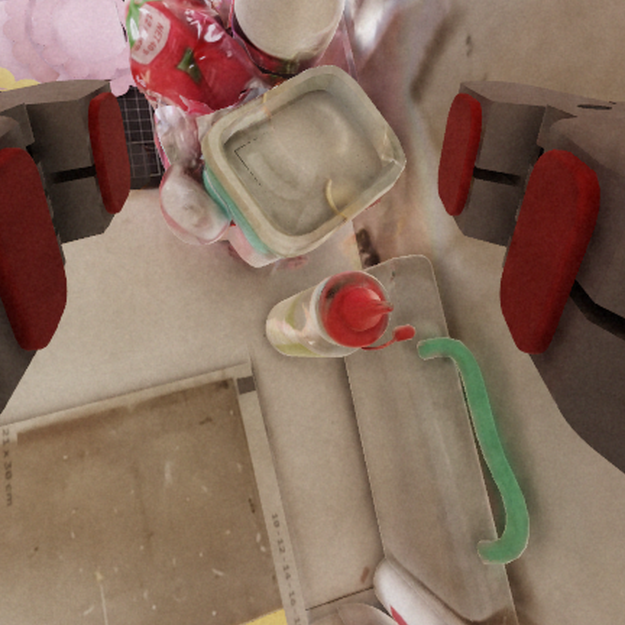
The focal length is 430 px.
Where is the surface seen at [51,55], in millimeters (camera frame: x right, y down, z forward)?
(-220, -216, 324)

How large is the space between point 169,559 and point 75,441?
10.4 cm

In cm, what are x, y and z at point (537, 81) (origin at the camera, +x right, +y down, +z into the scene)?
(10.4, -10.8, 19.9)

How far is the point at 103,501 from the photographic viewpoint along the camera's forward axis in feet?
1.021

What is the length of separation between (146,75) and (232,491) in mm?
300

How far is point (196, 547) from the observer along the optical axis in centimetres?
32.4

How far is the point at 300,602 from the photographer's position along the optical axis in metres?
0.340

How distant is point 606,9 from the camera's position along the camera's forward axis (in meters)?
0.165

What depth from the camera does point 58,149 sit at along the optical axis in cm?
9.4

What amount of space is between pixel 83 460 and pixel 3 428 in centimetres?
6.0

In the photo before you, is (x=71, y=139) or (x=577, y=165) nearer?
(x=577, y=165)

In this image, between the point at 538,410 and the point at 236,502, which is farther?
the point at 236,502

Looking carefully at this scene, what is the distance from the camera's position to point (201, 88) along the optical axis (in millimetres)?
273

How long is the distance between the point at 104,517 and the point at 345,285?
23.6cm

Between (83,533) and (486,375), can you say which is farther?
(83,533)

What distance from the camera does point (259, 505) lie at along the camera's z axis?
0.341m

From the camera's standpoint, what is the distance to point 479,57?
22.6cm
